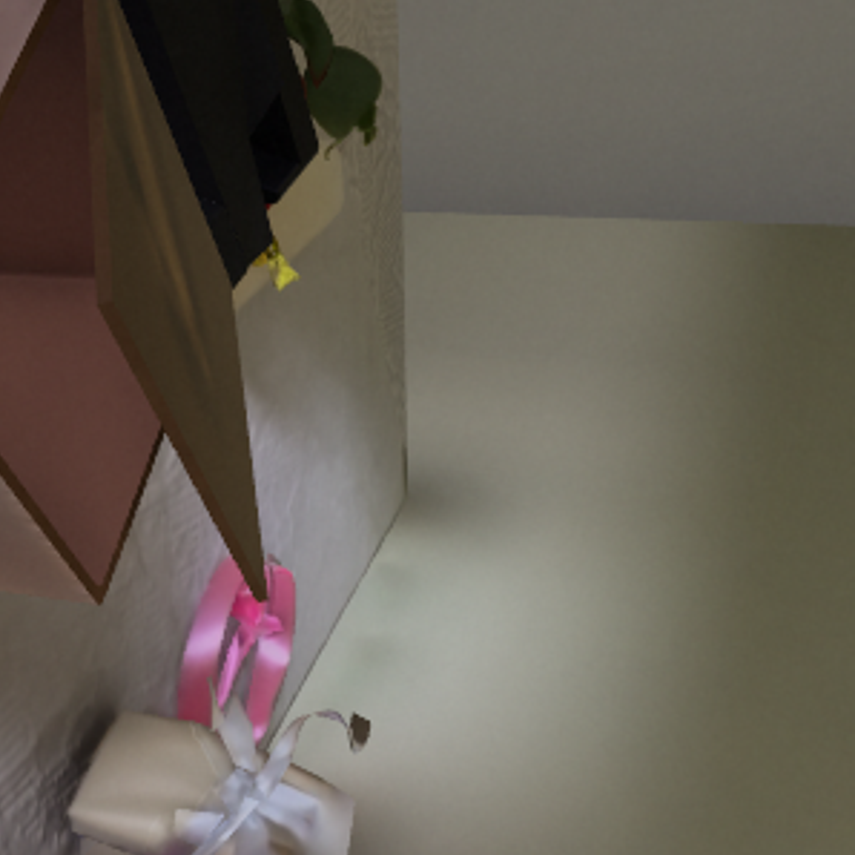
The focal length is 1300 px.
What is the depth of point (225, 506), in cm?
16.4
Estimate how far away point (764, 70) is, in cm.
168.3
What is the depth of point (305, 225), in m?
0.78
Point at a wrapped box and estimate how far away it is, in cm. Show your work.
Position in the image: (133, 819)
Edge pixels: (80, 849), (323, 778)
Span in the image = sqrt((323 - 80)**2 + (849 - 778)**2) = 253 px
Actual span ~ 12.2 cm
Distance from the camera = focal length * actual span / span in the image = 1300 * 12.2 / 253 = 62.7 cm
